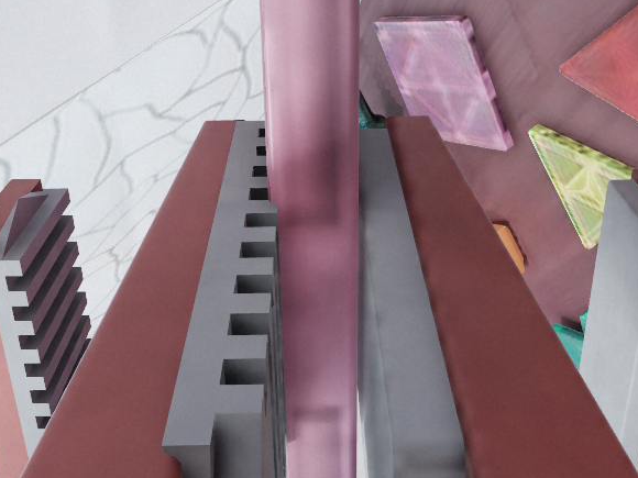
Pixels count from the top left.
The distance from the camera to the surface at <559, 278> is 0.480 meters.
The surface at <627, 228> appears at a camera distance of 0.102 meters.
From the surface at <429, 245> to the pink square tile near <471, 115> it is 0.403 meters.
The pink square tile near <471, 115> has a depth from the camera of 0.441 meters.
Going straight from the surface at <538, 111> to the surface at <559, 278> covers 0.117 meters.
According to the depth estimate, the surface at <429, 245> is 0.050 meters from the camera.
